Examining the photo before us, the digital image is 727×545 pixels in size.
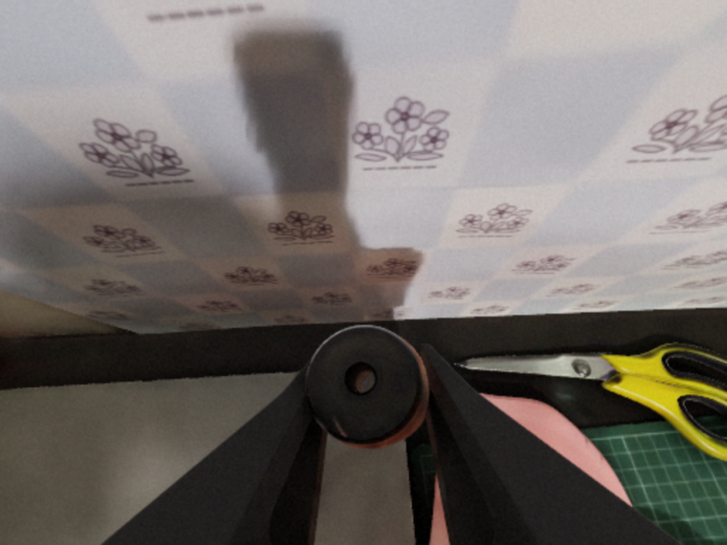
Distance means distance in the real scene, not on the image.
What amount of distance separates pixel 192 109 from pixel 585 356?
0.970 feet

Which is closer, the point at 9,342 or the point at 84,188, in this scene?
the point at 84,188

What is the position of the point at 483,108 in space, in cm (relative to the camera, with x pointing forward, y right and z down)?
(7.5, 3.3, -4.5)

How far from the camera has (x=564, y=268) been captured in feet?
0.528

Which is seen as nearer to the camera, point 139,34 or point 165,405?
point 139,34

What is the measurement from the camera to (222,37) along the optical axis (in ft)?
0.202

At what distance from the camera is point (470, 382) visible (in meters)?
0.227

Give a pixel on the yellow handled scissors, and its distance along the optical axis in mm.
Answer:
(659, 399), 203 mm

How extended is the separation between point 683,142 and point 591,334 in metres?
0.207

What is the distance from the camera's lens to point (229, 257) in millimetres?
147

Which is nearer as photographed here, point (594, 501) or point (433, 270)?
point (594, 501)

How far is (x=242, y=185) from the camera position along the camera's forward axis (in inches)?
3.98

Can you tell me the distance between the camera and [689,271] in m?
0.168

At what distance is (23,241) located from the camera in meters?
0.126

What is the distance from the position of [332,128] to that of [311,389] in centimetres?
7.6

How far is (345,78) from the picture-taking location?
7.0 centimetres

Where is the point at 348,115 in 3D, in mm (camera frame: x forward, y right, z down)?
(78, -4, -45)

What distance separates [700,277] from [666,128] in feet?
0.564
